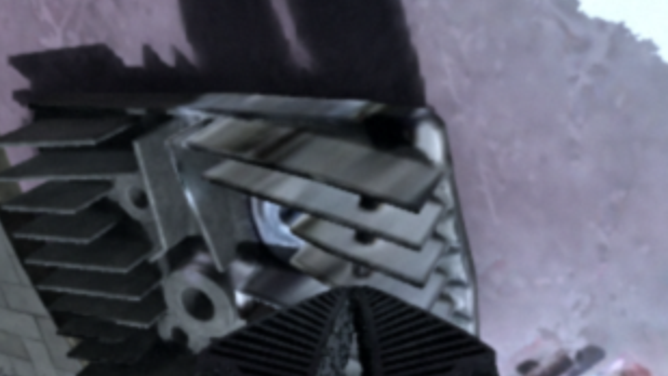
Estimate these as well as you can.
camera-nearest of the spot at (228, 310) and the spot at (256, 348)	spot at (256, 348)
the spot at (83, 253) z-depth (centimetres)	23.1
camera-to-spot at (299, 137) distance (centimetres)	18.6
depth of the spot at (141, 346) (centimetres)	24.9
